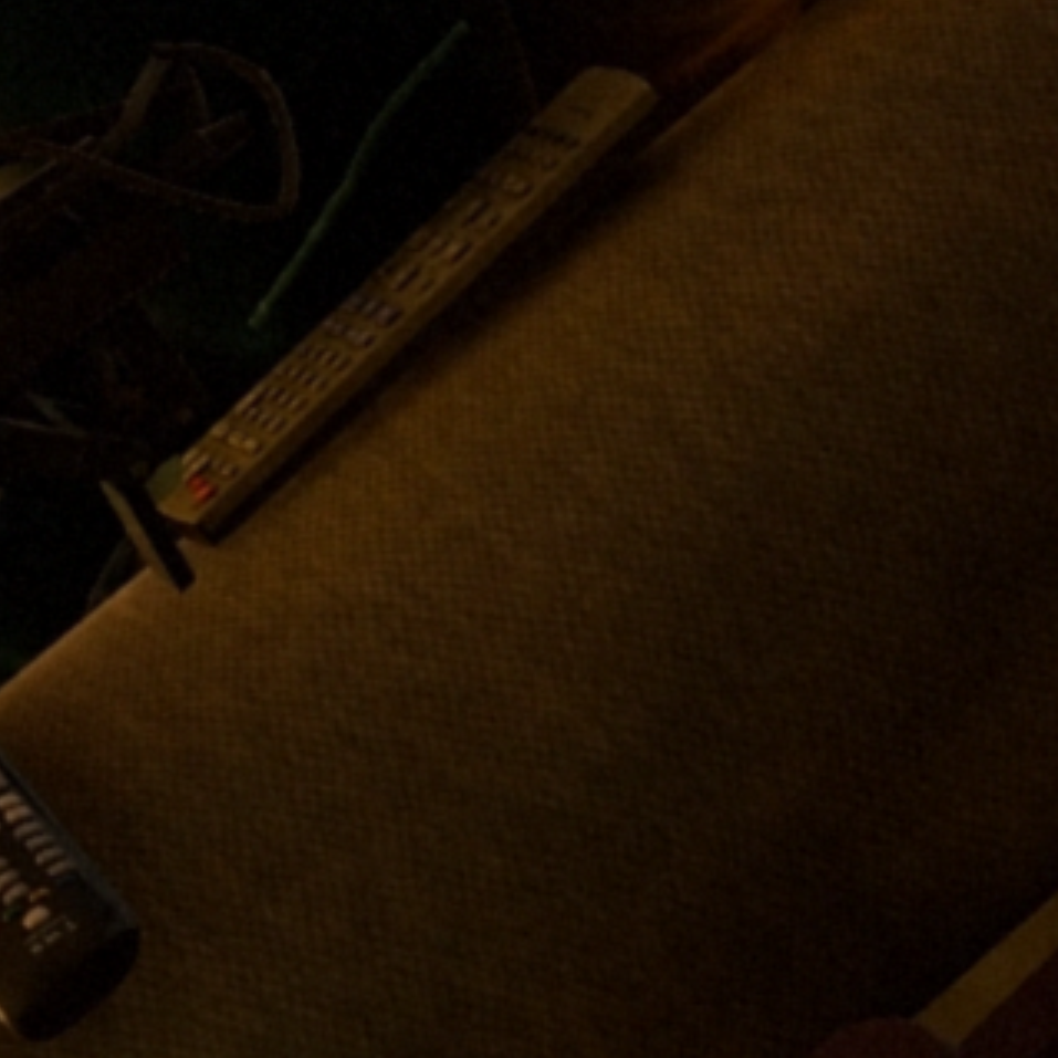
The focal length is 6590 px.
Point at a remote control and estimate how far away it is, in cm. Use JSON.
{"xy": [203, 505], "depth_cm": 193.6}
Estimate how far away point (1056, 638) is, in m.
1.855
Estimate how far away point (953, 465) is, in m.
1.857
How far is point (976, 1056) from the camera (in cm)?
127.0
